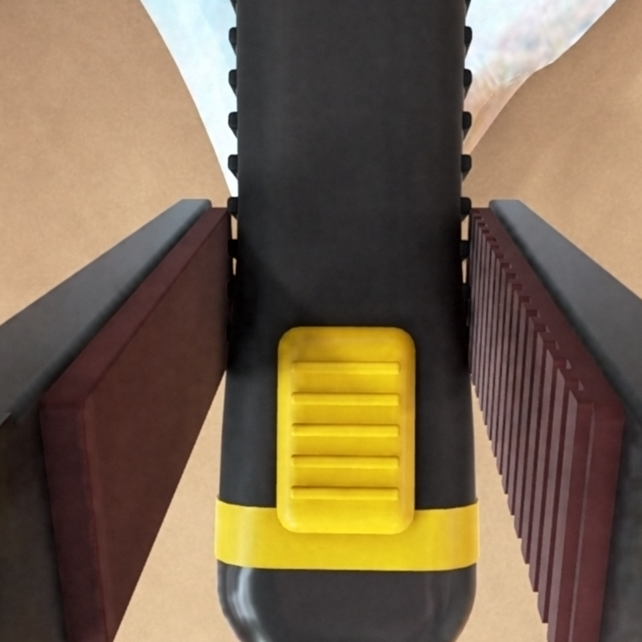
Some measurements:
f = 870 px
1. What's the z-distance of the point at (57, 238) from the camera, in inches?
approx. 11 inches
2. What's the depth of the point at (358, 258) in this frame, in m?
approx. 0.12 metres
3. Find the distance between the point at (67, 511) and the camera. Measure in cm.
approx. 6 centimetres
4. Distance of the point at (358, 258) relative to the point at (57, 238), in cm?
approx. 18 centimetres
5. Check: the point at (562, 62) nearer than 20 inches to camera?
yes
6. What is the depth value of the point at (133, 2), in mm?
approx. 275 millimetres
